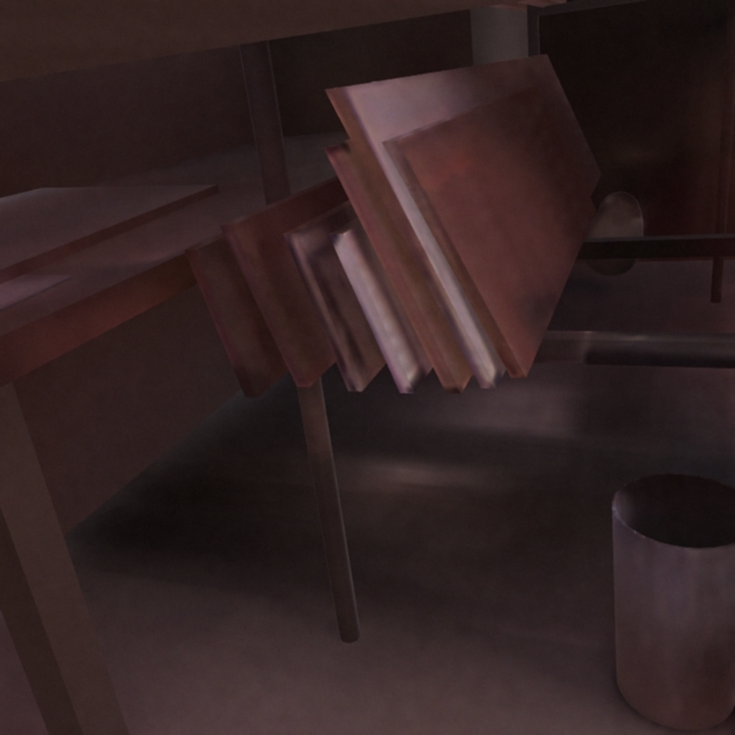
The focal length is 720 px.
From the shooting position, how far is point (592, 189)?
1.381 m

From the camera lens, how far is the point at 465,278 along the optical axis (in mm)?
607

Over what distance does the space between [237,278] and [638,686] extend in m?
0.680

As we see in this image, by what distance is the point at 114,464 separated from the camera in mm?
1541

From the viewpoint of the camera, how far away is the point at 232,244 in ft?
2.071

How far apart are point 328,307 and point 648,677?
60.2 centimetres

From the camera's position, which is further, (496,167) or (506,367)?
(496,167)

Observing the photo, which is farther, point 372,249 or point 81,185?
point 81,185

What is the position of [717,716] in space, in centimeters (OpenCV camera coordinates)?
(41.3, 41.2, 85.6)

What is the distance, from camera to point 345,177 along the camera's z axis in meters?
0.570

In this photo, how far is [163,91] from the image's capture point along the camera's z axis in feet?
5.416

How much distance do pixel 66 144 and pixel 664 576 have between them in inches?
49.85

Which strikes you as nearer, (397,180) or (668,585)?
(397,180)

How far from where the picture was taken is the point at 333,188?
31.74 inches

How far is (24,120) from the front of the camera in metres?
1.297

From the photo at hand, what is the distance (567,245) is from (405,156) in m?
0.422

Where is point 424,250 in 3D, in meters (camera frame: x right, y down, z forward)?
(0.046, -0.095, 0.584)
